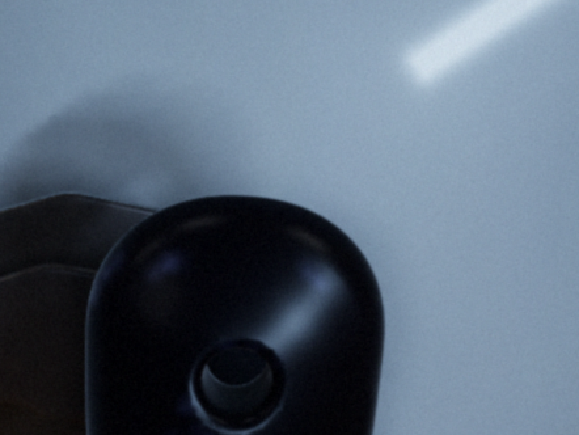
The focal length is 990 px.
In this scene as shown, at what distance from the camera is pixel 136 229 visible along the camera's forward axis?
79 mm

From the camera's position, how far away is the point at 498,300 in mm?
122

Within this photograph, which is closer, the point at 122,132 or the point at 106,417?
the point at 106,417

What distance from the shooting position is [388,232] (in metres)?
0.118

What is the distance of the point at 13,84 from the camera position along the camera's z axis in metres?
0.110

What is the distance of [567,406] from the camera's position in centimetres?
12.7

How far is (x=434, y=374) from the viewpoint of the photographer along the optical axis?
0.124 metres

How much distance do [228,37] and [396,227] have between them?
0.030m

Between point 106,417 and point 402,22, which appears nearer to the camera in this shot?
point 106,417

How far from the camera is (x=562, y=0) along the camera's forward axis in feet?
0.366

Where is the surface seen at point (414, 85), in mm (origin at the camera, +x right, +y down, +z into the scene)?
(14, -15, 113)

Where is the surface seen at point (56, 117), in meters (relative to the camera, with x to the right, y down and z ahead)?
(-0.026, -0.011, 0.111)

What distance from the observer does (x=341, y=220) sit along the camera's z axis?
11.7 centimetres

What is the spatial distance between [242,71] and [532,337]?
49 millimetres

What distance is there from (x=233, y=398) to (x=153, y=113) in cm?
4.2

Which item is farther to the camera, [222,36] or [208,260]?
[222,36]

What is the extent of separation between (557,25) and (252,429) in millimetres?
61

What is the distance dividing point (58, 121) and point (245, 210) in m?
0.042

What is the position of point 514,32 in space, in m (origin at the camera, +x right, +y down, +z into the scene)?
(0.025, -0.021, 0.112)

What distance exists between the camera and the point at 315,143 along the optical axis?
114 millimetres
